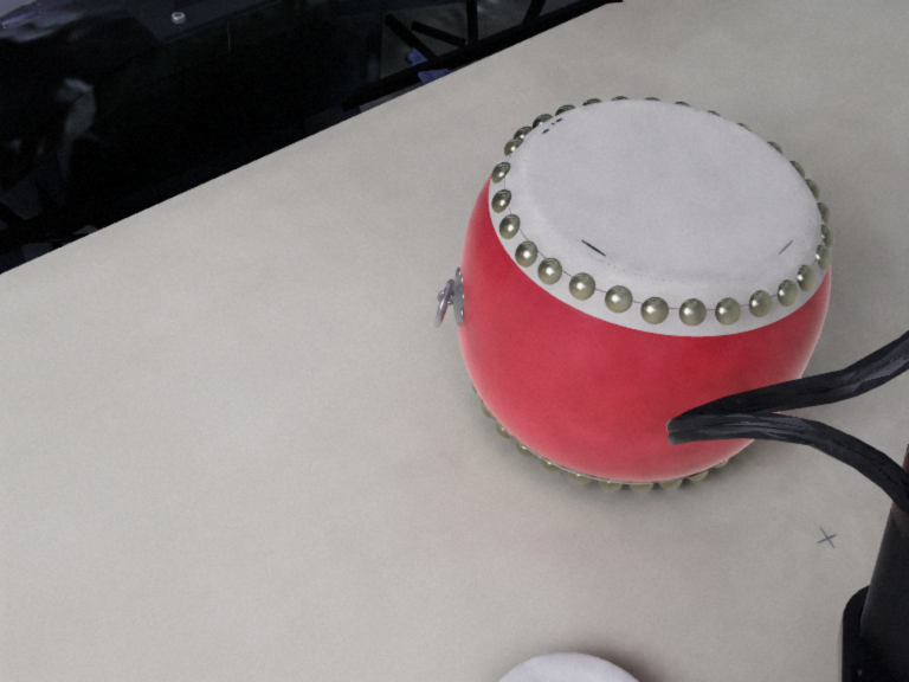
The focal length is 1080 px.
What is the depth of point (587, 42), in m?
0.644
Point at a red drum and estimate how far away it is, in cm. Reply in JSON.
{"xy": [671, 240], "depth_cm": 35.8}
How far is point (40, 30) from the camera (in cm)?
55.9
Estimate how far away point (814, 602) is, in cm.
39.5
